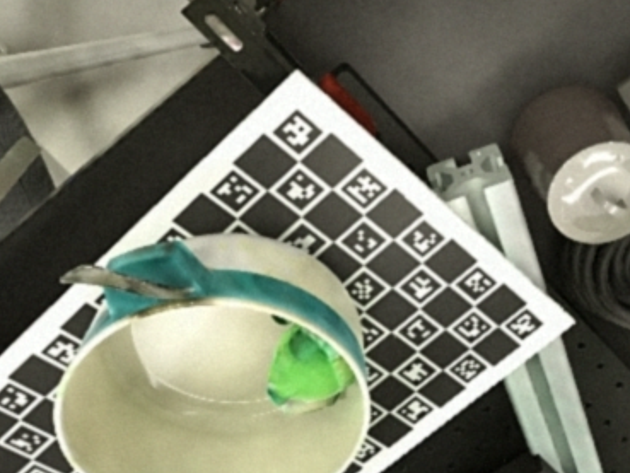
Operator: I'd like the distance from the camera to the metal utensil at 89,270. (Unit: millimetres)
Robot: 244 mm
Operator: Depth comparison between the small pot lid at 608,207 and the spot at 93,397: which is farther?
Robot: The spot at 93,397
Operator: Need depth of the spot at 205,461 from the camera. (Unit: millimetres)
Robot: 362 mm
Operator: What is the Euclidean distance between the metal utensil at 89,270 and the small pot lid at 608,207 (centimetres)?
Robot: 20.7 cm
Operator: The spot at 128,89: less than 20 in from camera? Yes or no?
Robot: No
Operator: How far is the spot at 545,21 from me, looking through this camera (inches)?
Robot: 12.7 in
